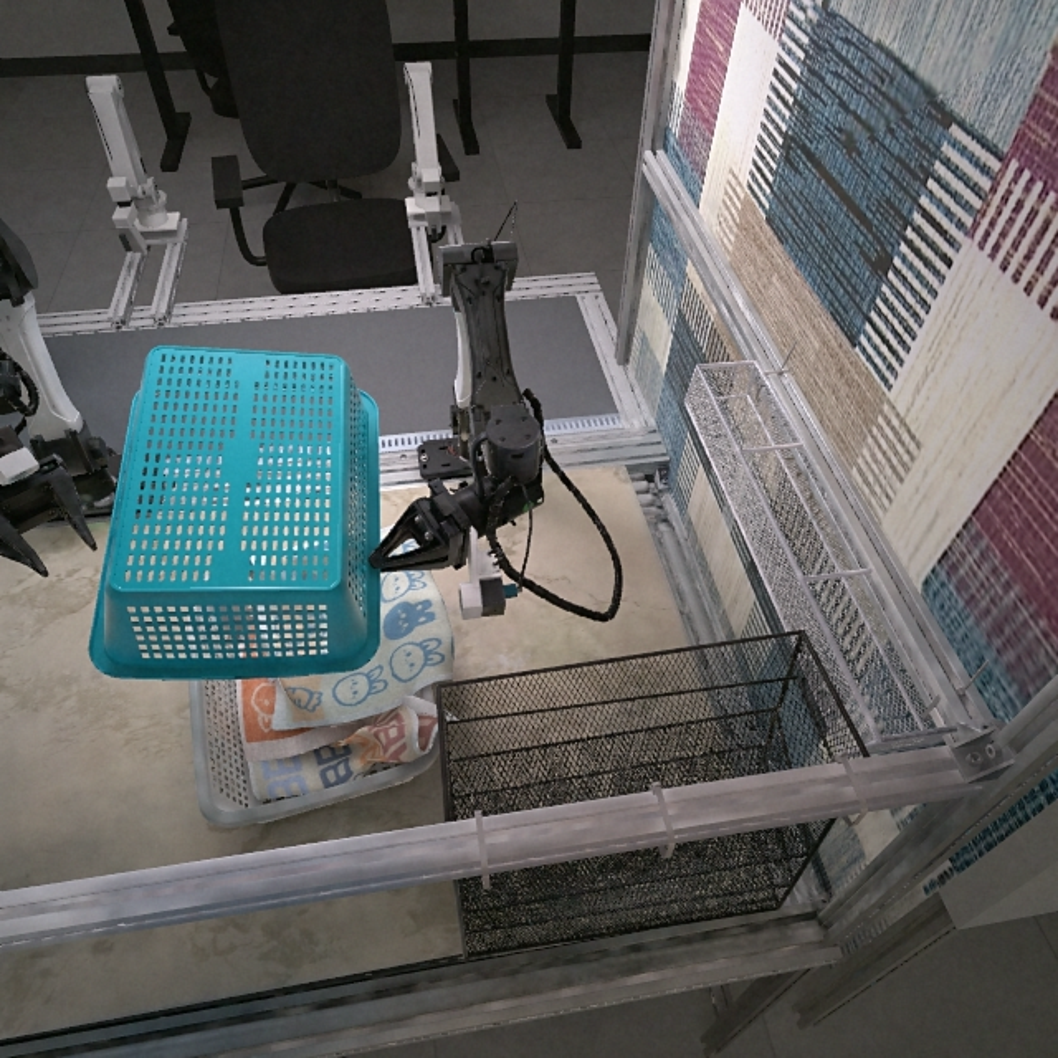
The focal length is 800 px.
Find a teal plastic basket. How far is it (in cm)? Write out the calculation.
Position in the image: (240, 462)
Edge pixels: (232, 679), (245, 350)
Size in the image = √((245 - 232)² + (679 - 350)²) = 329 px
Real size ≈ 32.8 cm
Distance = focal length × real size / size in the image = 800 × 32.8 / 329 = 79.8 cm
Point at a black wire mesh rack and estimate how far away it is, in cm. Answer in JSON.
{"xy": [655, 787], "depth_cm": 56.3}
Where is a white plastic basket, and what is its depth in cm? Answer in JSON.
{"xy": [225, 807], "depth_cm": 86.8}
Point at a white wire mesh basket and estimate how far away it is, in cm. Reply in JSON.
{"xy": [919, 741], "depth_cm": 63.9}
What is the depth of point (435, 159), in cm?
161.2
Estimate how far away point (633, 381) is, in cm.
149.9
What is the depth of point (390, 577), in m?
1.029
